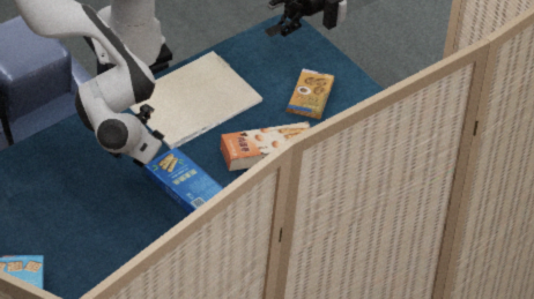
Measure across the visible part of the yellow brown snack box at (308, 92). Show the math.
True size ≈ 8.9 cm
Edges: (294, 88), (326, 99)
Apparent size = sqrt((326 - 294)^2 + (99 - 88)^2) = 34 px
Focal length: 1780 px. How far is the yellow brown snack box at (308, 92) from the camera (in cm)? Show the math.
Distance = focal length * true size / apparent size = 1780 * 8.9 / 34 = 465.9 cm
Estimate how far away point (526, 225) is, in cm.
408.6
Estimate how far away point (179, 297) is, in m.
3.123
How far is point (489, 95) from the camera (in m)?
3.521
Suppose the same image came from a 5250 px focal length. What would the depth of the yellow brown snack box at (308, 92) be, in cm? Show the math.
Distance = focal length * true size / apparent size = 5250 * 8.9 / 34 = 1374.3 cm
